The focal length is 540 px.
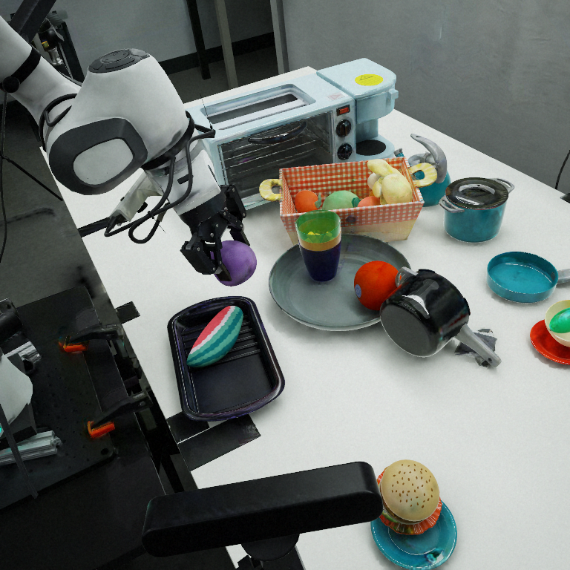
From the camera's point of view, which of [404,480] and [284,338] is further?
[284,338]

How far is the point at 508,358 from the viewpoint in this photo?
0.816 meters

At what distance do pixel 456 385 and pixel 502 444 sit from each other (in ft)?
0.352

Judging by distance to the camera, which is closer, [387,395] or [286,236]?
[387,395]

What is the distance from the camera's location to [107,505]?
2.482 ft

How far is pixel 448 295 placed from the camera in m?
0.781

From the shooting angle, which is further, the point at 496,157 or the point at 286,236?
the point at 496,157

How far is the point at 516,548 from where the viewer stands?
2.004 ft

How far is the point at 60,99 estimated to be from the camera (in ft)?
2.190

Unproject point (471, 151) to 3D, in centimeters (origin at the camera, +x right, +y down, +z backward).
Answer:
(44.9, -32.1, -129.8)

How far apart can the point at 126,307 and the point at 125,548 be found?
0.426 meters

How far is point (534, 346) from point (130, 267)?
75.1 cm

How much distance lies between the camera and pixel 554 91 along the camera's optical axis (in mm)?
1535

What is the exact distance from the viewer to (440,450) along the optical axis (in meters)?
0.712

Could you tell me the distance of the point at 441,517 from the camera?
637mm

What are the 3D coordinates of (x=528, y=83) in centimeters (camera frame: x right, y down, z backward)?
(72.0, -59.5, -159.3)

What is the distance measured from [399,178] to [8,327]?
79.3cm

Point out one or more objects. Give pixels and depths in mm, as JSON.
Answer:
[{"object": "teal pot", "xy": [476, 223], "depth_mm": 995}, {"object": "purple toy fruit", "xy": [240, 254], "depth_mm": 836}, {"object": "black pot", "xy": [403, 313], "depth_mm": 783}, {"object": "toy hamburger", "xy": [407, 485], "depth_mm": 602}, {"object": "teal frying pan", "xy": [542, 279], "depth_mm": 935}]
